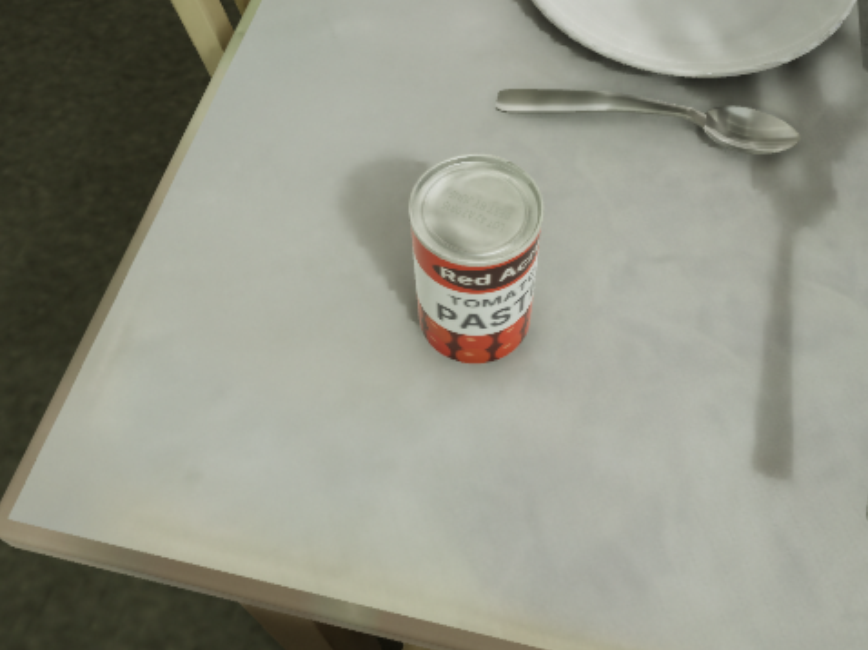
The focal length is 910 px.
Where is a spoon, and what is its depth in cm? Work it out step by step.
Pixel: (759, 137)
Opposite edges: (503, 89), (800, 139)
Size in pixels = √((800 - 503)² + (139 - 89)²) = 301 px
Physical size ≈ 16.3 cm
Distance = focal length × physical size / size in pixels = 910 × 16.3 / 301 = 49.3 cm
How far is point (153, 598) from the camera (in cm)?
111.2
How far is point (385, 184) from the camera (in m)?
0.473
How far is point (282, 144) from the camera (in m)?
0.483
